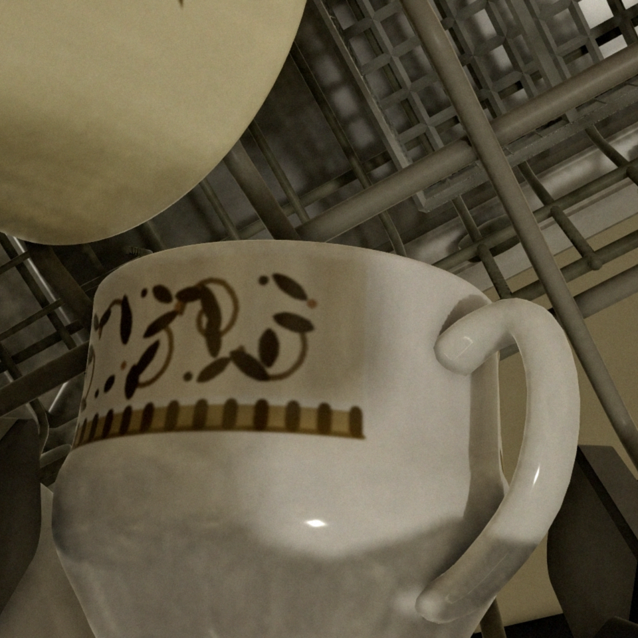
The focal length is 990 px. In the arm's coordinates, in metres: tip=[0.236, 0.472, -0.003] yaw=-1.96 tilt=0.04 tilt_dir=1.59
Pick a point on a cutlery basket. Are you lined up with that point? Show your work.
Cutlery basket: pixel (526, 16)
Where the gripper would land: (309, 398)
Gap right in the image: about 0.063 m
Gap up in the image: about 0.075 m
Image right, in the arm's axes = (cos(yaw), sin(yaw)) = (cos(-1.96), sin(-1.96)) = (-0.379, -0.925)
Image up, in the arm's axes = (-sin(yaw), cos(yaw)) = (0.925, -0.379)
Move = gap right * image right + gap up * image up = 0.063 * (-0.379, -0.925) + 0.075 * (0.925, -0.379) = (0.045, -0.087) m
Goal = tip + move = (0.236, 0.472) + (0.045, -0.087) = (0.281, 0.385) m
Distance to move = sqrt(0.045^2 + (-0.087)^2) = 0.098 m
Lined up (within 0.02 m)? 0.098 >= 0.02, so no
